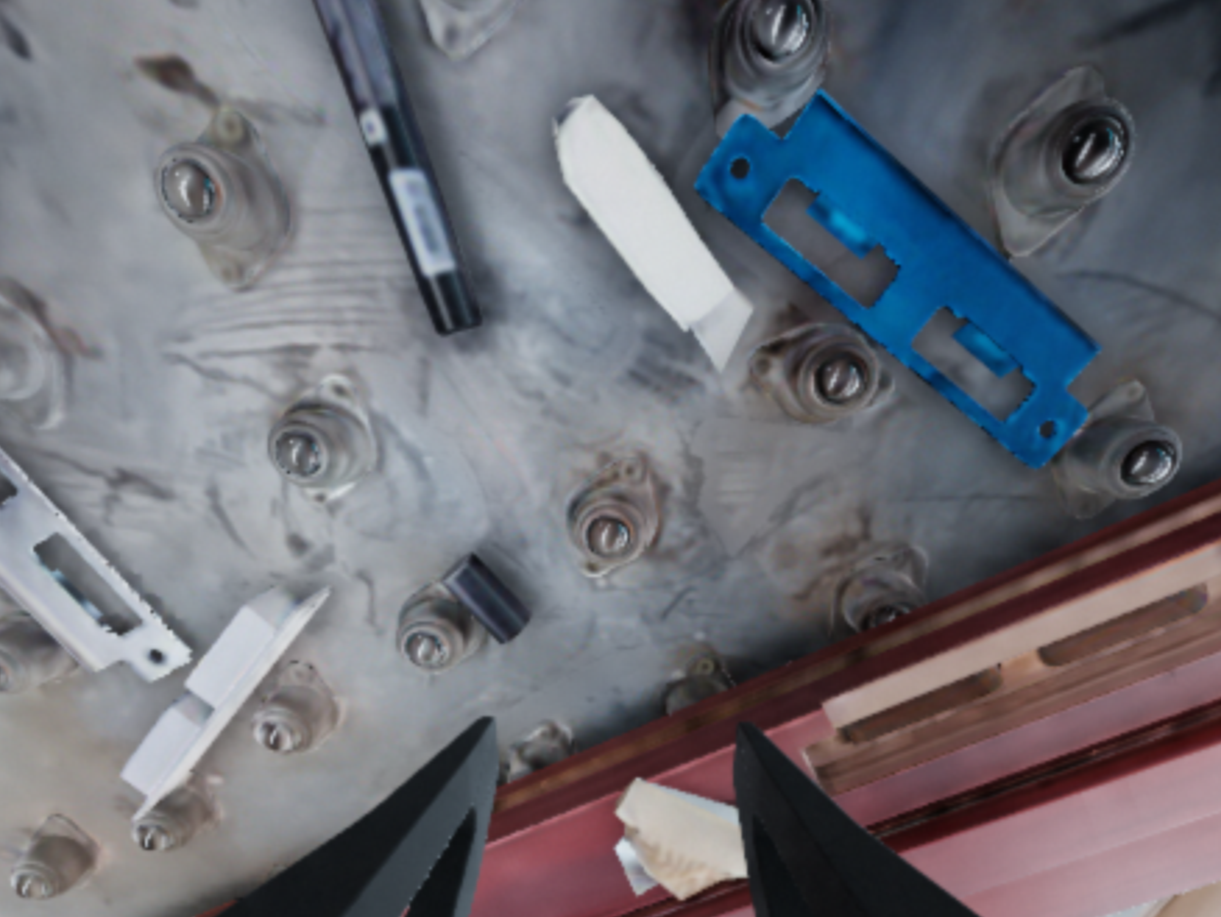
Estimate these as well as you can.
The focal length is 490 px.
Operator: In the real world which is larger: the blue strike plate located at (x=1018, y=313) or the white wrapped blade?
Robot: the blue strike plate
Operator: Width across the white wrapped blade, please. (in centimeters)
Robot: about 2.1 cm
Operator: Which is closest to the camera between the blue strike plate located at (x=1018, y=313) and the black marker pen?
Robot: the black marker pen
